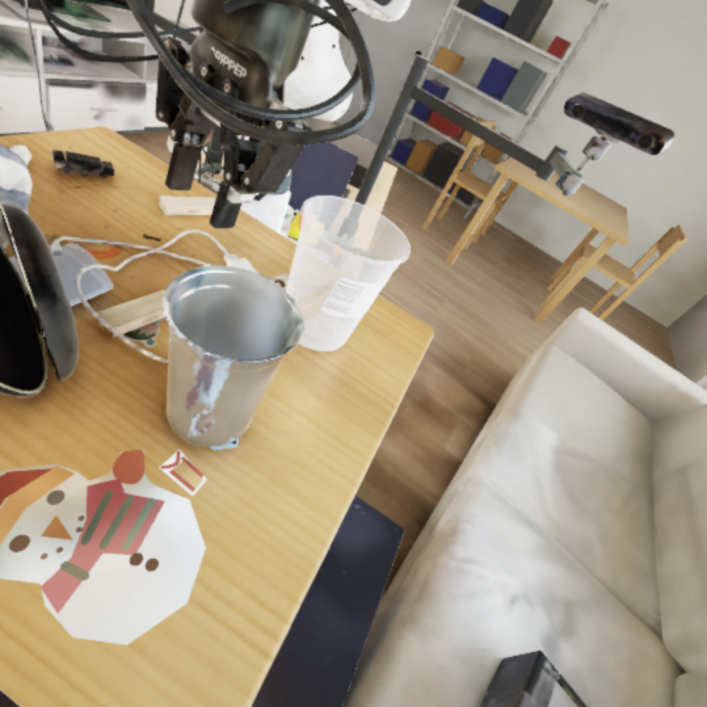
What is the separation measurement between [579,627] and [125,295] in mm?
1213

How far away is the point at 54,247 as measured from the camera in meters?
0.365

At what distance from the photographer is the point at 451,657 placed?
33.89 inches

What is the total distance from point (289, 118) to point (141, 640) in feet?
0.986

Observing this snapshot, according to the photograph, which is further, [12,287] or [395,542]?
[395,542]

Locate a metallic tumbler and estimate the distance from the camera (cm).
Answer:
[221,375], 26.3 cm

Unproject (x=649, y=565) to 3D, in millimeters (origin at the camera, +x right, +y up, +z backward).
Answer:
(877, -626, -1276)

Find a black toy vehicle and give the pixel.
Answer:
(62,163)

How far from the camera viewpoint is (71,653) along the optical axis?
227 millimetres

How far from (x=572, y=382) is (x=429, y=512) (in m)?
0.847

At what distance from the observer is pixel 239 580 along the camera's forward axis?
0.924ft

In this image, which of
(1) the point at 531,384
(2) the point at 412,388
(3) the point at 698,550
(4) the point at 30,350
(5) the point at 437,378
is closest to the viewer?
(4) the point at 30,350

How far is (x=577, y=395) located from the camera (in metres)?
1.728

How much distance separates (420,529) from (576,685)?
0.588 meters

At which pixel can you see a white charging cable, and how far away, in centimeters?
[227, 256], 48.3 centimeters

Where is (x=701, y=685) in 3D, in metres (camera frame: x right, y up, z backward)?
(0.786, -0.748, -0.994)

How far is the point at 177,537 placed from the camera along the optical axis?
11.18 inches

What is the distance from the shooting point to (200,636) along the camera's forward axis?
25.4cm

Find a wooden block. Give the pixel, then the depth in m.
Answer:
[167, 203], 0.517 m

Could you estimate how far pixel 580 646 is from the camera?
3.270 feet

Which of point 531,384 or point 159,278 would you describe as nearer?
point 159,278
